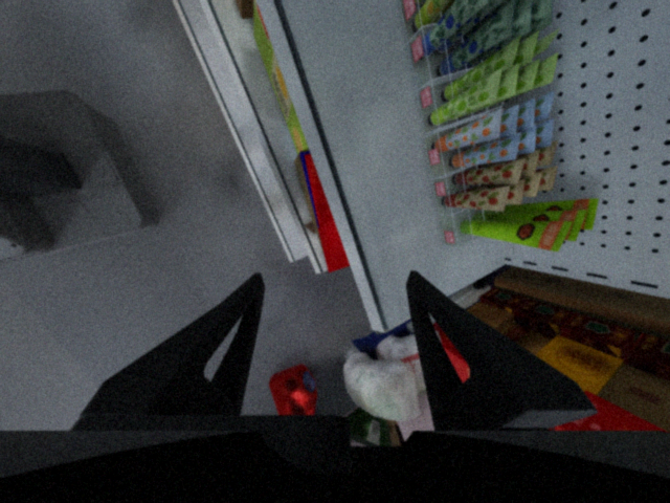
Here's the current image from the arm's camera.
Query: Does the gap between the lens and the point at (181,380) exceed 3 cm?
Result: yes
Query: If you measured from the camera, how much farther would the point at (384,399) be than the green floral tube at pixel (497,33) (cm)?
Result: 105.3
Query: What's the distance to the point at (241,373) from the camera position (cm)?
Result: 10.7
